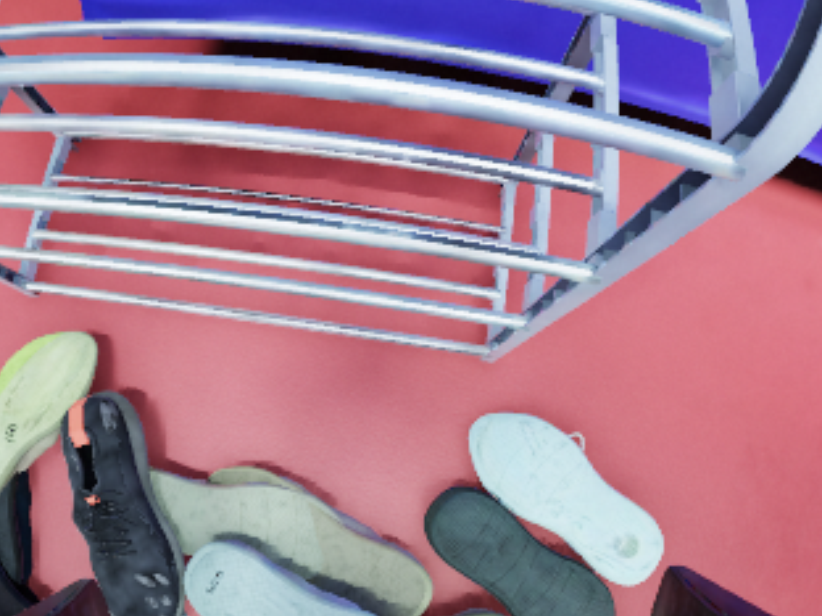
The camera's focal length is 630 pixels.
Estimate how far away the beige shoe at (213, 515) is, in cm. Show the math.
Real size ≈ 17.2 cm
Opposite edges: (158, 504), (316, 536)
Apparent size = √((316 − 158)² + (536 − 504)²) = 161 px
Depth = focal length × real size / apparent size = 630 × 17.2 / 161 = 67.3 cm
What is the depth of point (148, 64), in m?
0.195
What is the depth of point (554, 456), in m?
0.658
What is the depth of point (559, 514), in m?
0.647
